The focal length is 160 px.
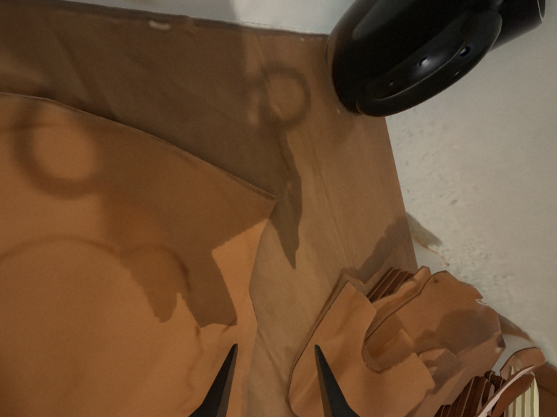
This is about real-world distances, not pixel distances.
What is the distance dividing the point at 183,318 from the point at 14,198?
0.089 metres

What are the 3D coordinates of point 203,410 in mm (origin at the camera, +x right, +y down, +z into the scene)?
(-31, 83, 67)

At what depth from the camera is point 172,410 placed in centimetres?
9.1

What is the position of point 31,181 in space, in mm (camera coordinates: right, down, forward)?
(-101, -11, 67)

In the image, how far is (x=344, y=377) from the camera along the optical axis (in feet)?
0.439

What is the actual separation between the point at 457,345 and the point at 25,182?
1.114ft

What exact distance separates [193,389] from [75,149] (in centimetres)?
14.1

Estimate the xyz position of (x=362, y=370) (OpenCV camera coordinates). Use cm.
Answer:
(6.9, 13.4, 13.5)

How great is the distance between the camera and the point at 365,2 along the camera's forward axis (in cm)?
11.0

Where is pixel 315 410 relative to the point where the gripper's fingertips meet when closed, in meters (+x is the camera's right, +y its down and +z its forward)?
(0.032, 0.080, 0.033)

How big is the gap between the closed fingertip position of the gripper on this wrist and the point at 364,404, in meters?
0.109

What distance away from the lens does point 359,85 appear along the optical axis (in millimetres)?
134

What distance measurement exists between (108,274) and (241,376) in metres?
0.105

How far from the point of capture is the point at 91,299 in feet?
0.246

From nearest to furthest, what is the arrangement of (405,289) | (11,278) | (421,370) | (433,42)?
1. (11,278)
2. (433,42)
3. (421,370)
4. (405,289)

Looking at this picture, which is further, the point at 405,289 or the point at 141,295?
the point at 405,289

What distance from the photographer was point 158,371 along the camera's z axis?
8.8cm

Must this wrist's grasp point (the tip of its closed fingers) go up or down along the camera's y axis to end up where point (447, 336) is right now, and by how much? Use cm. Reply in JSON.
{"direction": "down", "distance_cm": 4.5}

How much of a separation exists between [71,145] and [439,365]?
303 mm

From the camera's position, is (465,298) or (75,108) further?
(465,298)

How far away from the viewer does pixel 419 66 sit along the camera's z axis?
0.360ft

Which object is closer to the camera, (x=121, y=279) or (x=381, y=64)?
(x=121, y=279)

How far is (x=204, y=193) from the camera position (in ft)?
0.324

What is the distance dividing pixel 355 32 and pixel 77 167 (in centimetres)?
18.7

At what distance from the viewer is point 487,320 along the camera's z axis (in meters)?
0.178

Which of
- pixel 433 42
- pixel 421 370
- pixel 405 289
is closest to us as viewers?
pixel 433 42

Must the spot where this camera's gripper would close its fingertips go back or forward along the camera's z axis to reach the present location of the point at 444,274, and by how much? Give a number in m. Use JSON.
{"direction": "forward", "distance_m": 0.068}
